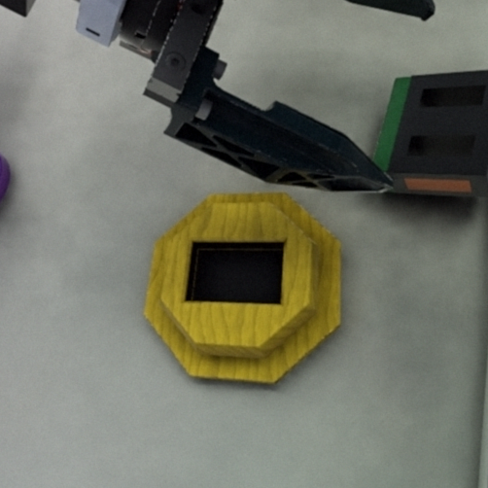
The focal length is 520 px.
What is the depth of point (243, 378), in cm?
19.3
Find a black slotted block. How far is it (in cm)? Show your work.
Location: (432, 136)
Edge pixels: (485, 69), (485, 197)
Size in the image = 197 - 69 = 128 px
True size: about 4.9 cm
Depth = focal length * true size / size in the image = 520 * 4.9 / 128 = 19.9 cm
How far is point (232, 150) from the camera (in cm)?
16.1
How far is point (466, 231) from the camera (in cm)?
19.7
